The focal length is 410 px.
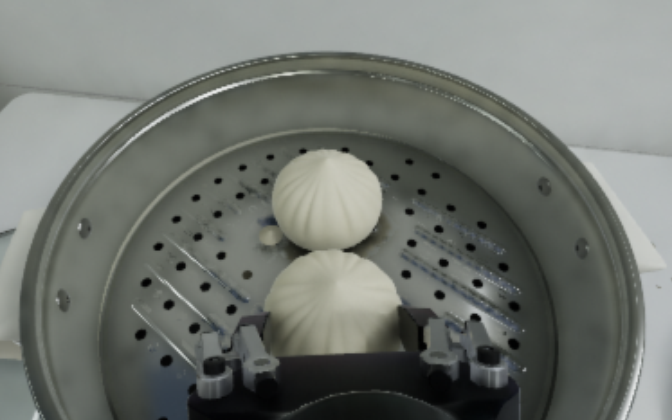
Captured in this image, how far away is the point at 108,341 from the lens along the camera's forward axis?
0.24m

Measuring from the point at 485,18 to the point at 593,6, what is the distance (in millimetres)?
101

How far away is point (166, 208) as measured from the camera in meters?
0.30

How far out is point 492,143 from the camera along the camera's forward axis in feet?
0.96

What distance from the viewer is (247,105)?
1.038 feet

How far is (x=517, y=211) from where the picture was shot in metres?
0.29

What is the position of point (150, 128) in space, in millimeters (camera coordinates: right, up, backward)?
(-126, 55, -269)

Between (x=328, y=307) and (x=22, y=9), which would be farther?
(x=22, y=9)

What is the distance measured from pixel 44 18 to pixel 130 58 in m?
0.11

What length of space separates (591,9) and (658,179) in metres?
0.24

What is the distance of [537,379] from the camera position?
0.23 metres

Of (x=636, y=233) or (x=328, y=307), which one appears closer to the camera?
(x=328, y=307)

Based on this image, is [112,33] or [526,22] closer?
[526,22]

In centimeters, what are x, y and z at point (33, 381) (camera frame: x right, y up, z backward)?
(-11.7, -6.6, -15.2)

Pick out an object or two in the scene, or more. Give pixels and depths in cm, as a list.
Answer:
- steamed baozi [326, 213]: 25.4 cm

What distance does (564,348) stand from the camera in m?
0.23

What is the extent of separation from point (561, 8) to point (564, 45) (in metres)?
0.04

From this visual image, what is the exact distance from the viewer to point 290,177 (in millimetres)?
267
